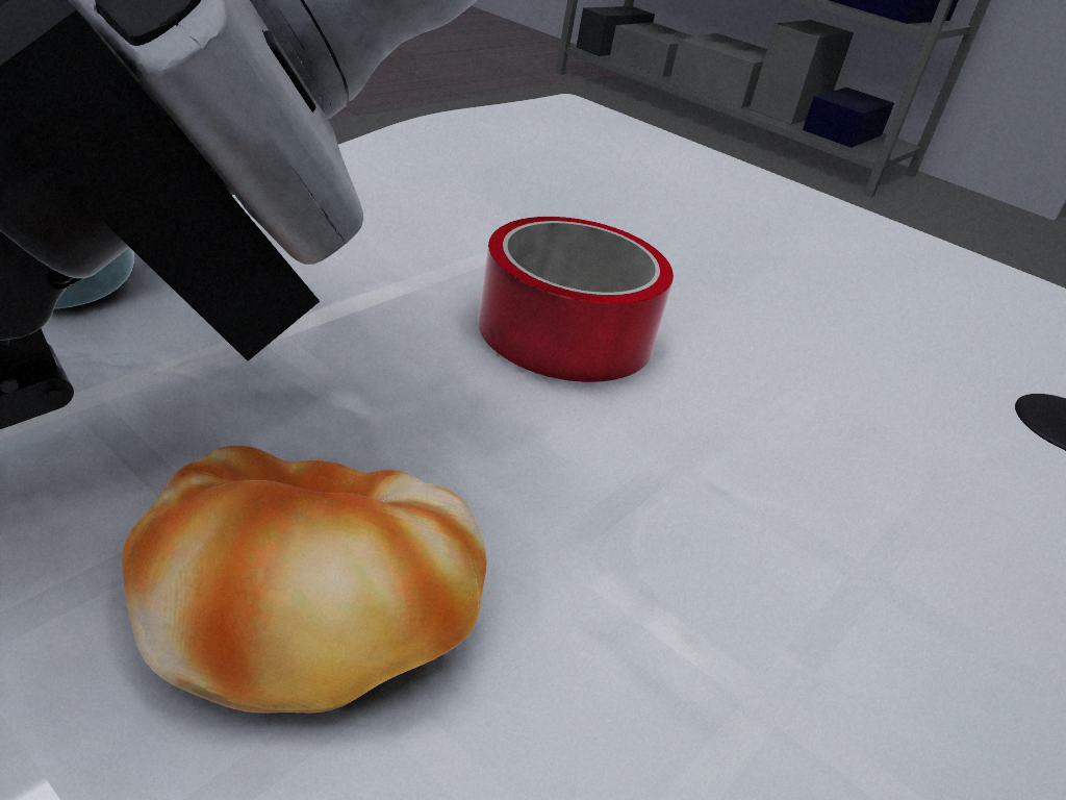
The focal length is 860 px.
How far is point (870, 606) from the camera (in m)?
0.331
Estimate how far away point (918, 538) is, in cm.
37.0
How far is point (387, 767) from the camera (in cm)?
24.7
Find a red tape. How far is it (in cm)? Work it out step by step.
Position in the image: (546, 286)
Opposite edges: (484, 277), (660, 321)
Size in the image = sqrt((660 - 484)^2 + (321 - 277)^2) = 181 px
True size: about 9.1 cm
Distance from the camera = focal length * true size / size in the image = 860 * 9.1 / 181 = 43.2 cm
